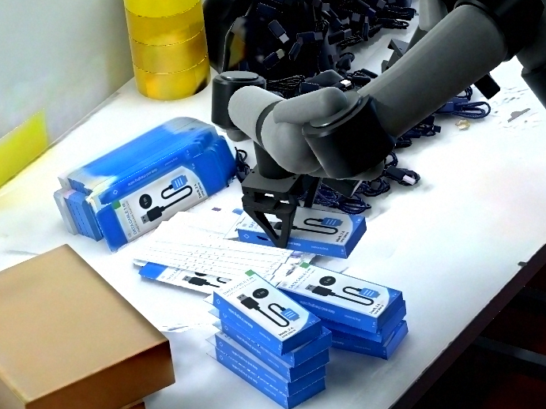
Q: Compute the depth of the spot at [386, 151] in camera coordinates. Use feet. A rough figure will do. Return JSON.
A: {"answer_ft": 9}
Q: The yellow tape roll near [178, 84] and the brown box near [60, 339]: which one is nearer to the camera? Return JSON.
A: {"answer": "brown box"}
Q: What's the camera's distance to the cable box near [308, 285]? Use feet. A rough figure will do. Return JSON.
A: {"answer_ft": 10}
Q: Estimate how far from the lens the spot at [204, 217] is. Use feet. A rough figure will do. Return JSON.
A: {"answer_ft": 11}
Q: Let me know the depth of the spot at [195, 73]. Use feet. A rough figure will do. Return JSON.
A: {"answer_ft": 12}
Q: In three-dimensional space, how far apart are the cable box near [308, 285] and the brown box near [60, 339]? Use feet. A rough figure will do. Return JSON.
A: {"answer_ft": 1}
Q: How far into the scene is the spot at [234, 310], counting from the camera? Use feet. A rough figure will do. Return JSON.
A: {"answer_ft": 10}
